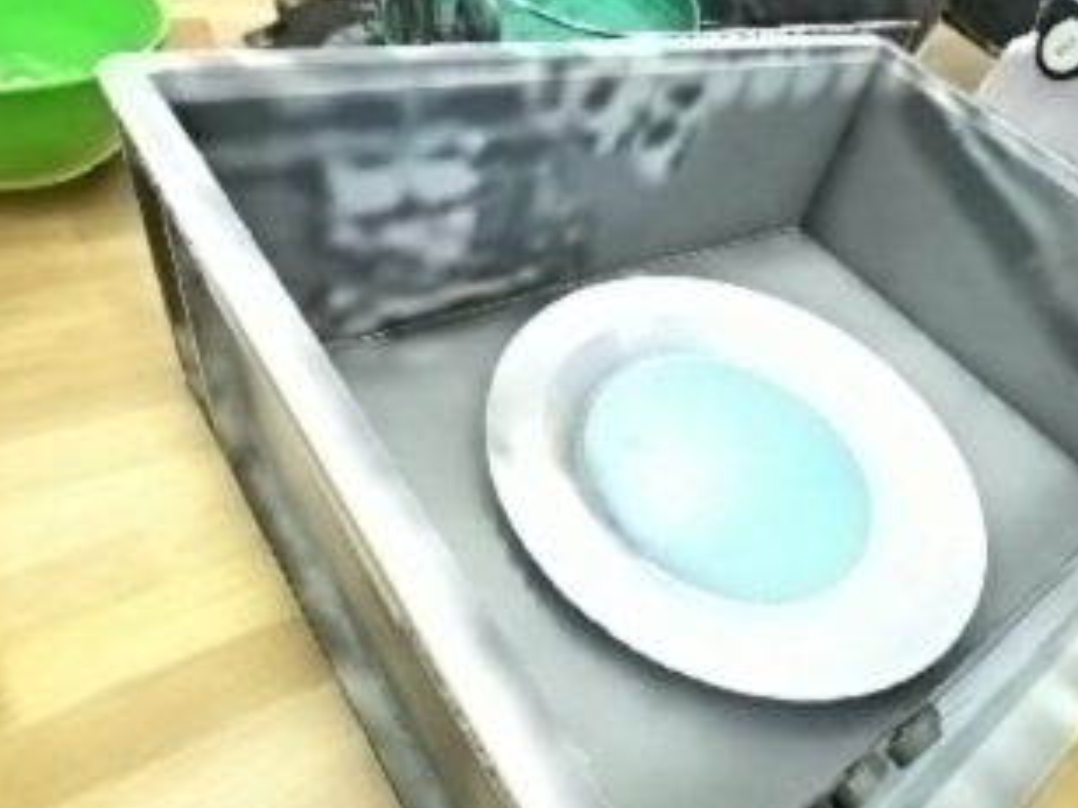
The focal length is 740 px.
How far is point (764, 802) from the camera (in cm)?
25.0
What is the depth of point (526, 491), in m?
0.286
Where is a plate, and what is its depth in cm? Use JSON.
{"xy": [719, 536], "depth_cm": 31.5}
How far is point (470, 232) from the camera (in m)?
0.334
